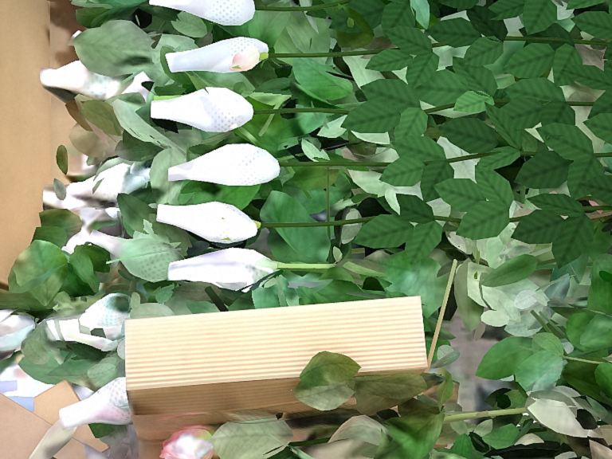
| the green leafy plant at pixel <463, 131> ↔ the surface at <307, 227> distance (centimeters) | 15 |
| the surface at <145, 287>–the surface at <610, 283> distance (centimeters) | 37 |
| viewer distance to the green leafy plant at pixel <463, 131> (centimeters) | 125 |
